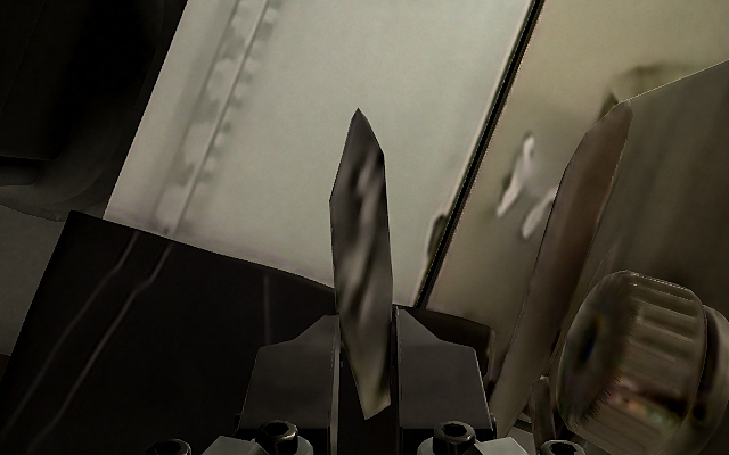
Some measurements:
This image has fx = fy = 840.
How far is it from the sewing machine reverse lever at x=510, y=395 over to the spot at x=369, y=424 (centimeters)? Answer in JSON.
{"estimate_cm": 8.4}
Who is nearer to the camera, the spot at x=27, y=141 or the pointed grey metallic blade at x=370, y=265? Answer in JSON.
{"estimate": "pointed grey metallic blade at x=370, y=265"}
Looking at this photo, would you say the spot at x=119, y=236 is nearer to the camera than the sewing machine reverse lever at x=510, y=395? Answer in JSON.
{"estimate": false}
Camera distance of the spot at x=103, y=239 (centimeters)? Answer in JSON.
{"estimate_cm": 30.7}
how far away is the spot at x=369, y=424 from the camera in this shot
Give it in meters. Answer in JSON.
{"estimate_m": 0.308}
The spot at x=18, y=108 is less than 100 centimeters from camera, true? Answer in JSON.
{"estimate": true}
